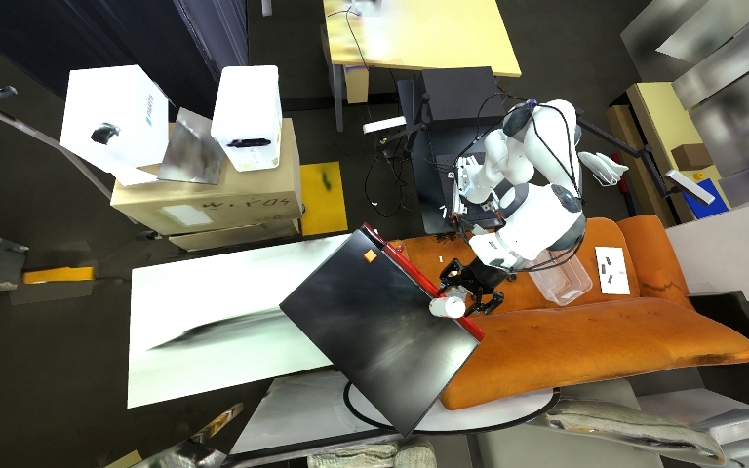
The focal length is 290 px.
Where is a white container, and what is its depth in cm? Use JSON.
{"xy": [258, 131], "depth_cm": 121.3}
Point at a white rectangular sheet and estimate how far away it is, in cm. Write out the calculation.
Position in the image: (621, 277)
Endpoints: (608, 247), (615, 294)
Size in the image = √((615 − 608)² + (294 − 247)²) = 48 px
True size ≈ 29.9 cm
Depth = focal length × true size / size in the image = 290 × 29.9 / 48 = 180.6 cm
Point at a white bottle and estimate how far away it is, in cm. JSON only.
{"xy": [439, 307], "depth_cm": 72.2}
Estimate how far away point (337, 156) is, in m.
2.438
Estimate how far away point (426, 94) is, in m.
1.263
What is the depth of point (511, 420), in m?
1.090
